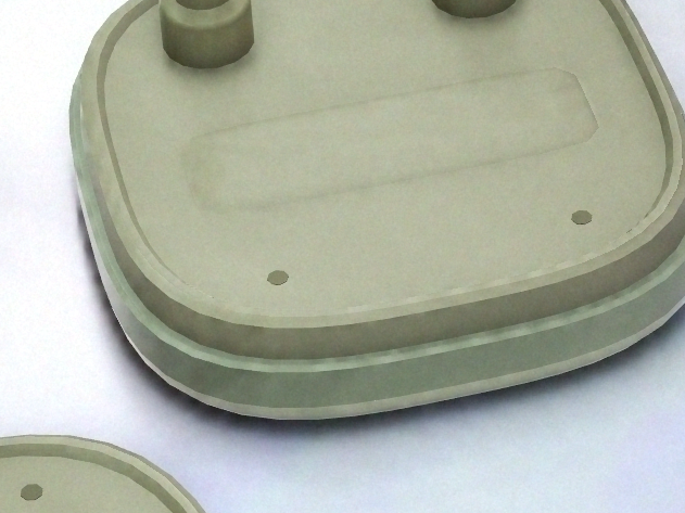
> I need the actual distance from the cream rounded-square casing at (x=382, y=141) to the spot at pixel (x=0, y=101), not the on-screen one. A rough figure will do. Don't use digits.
Nine centimetres
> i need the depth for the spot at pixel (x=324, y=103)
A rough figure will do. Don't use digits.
Fifty-nine centimetres
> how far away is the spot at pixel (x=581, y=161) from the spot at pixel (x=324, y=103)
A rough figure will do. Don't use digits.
Five centimetres
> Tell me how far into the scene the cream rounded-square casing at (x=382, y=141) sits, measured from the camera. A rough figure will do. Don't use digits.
Fifty-eight centimetres
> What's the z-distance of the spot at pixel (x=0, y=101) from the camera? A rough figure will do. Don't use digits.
Sixty-four centimetres
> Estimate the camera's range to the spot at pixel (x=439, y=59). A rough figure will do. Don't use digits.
Sixty centimetres
